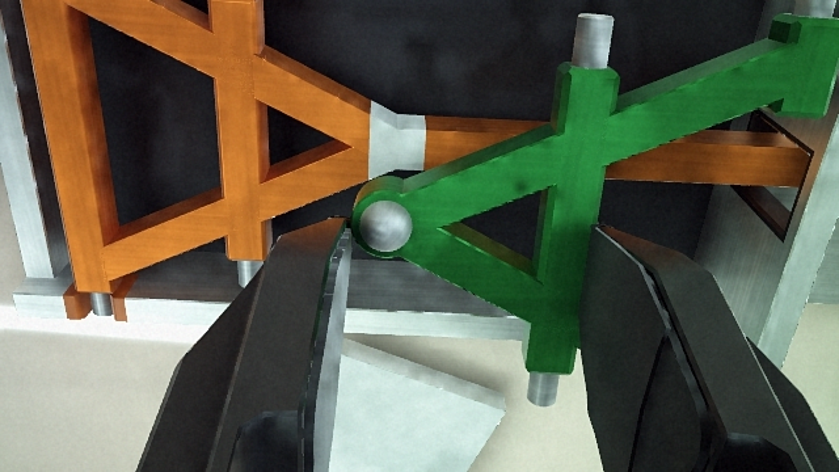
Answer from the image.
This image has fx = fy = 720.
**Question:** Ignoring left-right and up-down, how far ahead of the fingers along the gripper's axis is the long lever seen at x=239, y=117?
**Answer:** Approx. 18 mm.

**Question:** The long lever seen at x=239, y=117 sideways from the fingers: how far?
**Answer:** Left 40 mm.

